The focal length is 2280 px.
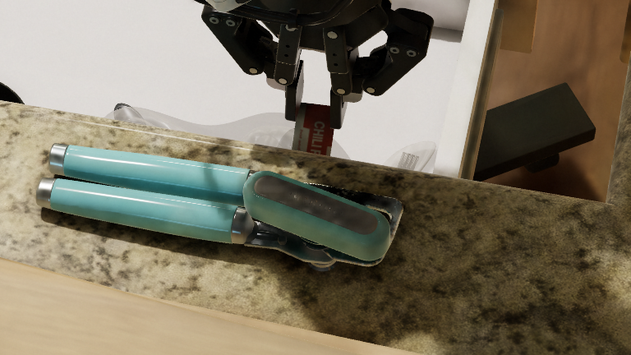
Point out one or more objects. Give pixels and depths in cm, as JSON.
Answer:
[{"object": "teal utensil", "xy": [197, 193], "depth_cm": 133.8}]

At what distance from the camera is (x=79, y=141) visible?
54.27 inches

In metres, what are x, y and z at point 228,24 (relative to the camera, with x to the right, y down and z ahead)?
(-0.050, -0.089, 1.322)

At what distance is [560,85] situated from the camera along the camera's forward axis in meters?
2.388

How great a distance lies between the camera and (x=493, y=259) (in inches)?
52.30

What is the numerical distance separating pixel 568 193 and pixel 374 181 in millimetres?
1061

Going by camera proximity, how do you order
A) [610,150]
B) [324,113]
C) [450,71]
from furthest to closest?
[610,150], [450,71], [324,113]

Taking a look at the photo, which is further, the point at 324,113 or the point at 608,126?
the point at 608,126

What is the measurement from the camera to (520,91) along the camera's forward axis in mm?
2475

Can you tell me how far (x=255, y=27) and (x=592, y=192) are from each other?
1094 mm

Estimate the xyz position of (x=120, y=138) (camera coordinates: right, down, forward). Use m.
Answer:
(-0.118, -0.024, 1.380)

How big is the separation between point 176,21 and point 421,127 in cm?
19.3

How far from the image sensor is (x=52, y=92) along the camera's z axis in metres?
1.559

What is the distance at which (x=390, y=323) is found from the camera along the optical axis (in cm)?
130.3

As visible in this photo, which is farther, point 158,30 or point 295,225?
point 158,30

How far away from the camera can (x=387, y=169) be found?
1368 mm

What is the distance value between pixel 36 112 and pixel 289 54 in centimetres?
17.0

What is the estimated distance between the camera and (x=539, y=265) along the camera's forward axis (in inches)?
52.20
